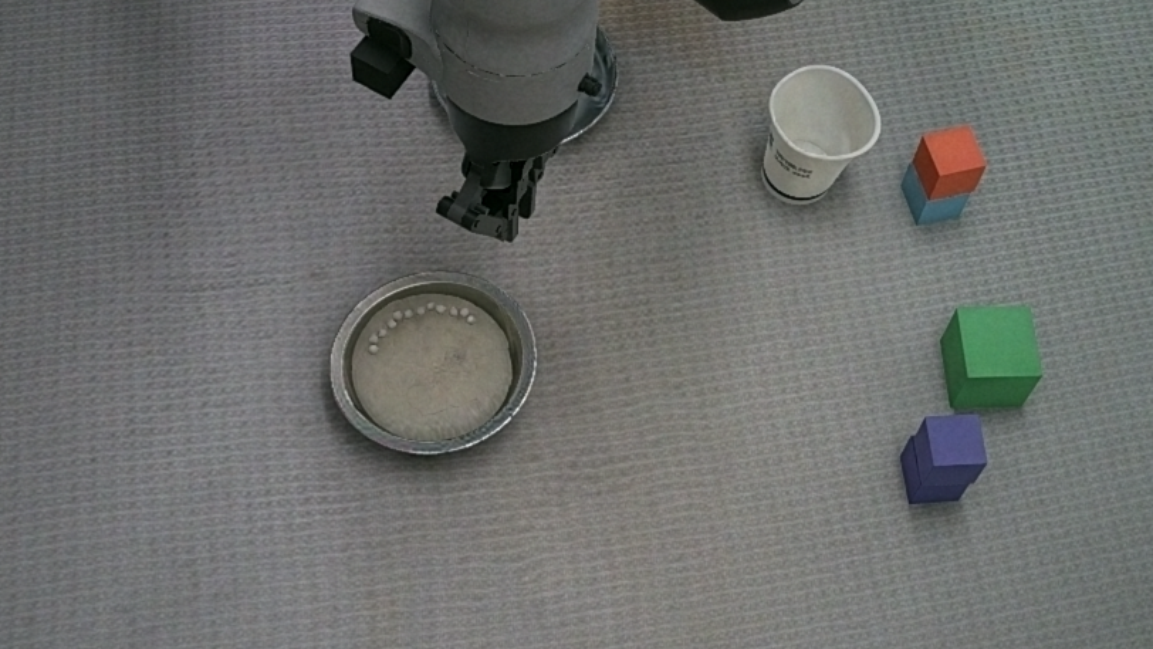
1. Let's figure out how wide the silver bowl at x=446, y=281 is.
around 0.136 m
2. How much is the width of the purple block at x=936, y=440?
around 0.047 m
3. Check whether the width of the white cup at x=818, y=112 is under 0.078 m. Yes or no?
no
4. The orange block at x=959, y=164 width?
around 0.049 m
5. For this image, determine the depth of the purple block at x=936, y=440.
around 1.069 m
